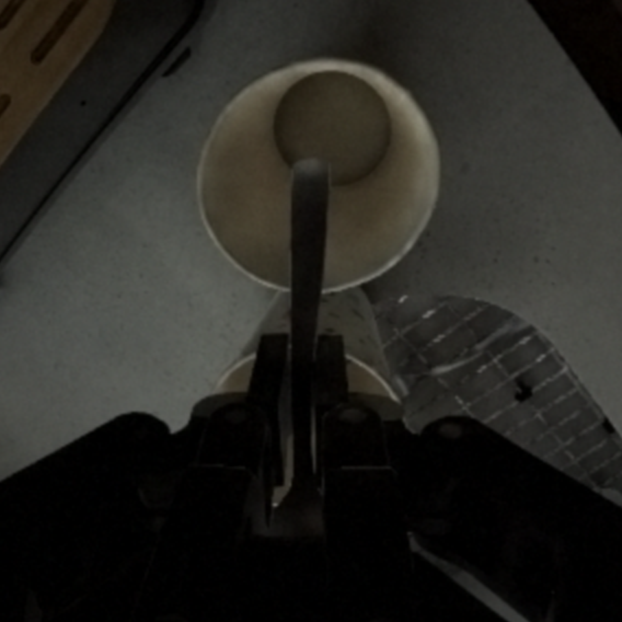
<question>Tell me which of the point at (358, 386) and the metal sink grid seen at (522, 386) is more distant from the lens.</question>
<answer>The metal sink grid seen at (522, 386)</answer>
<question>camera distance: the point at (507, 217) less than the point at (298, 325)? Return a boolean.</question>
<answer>False</answer>
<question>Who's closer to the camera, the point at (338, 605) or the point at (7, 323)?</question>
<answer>The point at (338, 605)</answer>
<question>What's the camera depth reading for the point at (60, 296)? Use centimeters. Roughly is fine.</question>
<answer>About 39 cm</answer>
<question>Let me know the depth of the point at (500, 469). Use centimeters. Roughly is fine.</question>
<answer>About 11 cm</answer>
